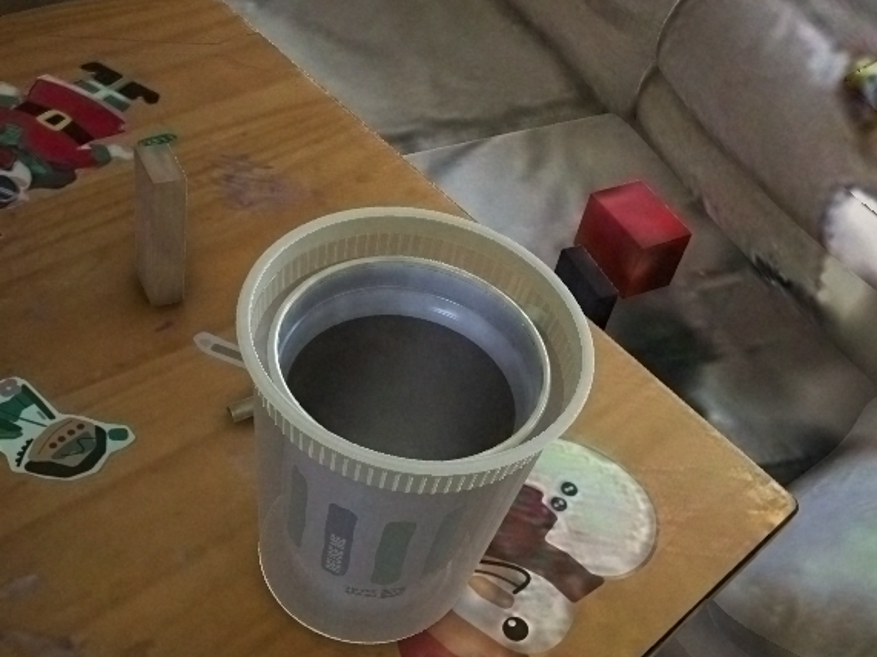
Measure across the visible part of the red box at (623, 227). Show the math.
Physical size: about 16.9 cm
Edges: (591, 191), (671, 281)
Apparent size = sqrt((671 - 591)^2 + (281 - 191)^2) = 120 px
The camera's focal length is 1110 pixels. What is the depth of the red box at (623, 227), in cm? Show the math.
Distance = focal length * physical size / apparent size = 1110 * 16.9 / 120 = 156.3 cm
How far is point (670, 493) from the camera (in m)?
0.53
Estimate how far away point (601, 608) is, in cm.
47.3
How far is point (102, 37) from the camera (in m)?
0.64
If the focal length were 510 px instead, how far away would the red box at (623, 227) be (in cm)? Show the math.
Distance = focal length * physical size / apparent size = 510 * 16.9 / 120 = 71.8 cm
